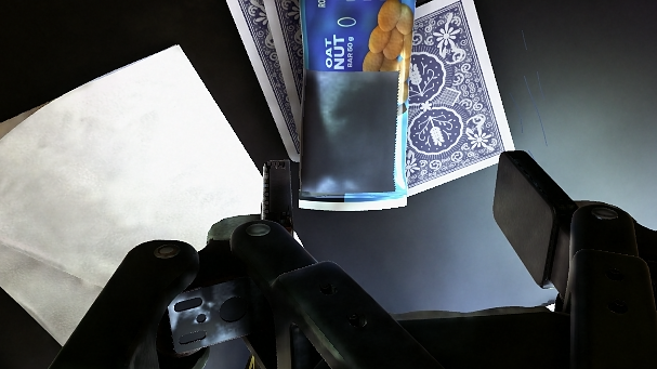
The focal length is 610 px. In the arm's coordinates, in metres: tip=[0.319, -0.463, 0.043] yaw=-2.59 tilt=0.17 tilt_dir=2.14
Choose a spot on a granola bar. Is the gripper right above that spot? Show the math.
Granola bar: at (357, 155)
Going straight down, the gripper lands at: (357, 62)
Gap right in the picture ≈ 0.002 m
Gap up in the picture ≈ -0.043 m
Picture right, in the arm's axes = (cos(yaw), sin(yaw)) = (cos(-2.59), sin(-2.59)) = (-0.852, -0.524)
Picture up, in the arm's axes = (-sin(yaw), cos(yaw)) = (0.524, -0.852)
Move = gap right * picture right + gap up * picture up = 0.002 * (-0.852, -0.524) + (-0.043) * (0.524, -0.852) = (-0.024, 0.036) m
Goal = tip + move = (0.319, -0.463) + (-0.024, 0.036) = (0.295, -0.427) m
Length of the move = sqrt((-0.024)^2 + 0.036^2) = 0.043 m
Lined up (within 0.02 m)? 0.043 >= 0.02, so no
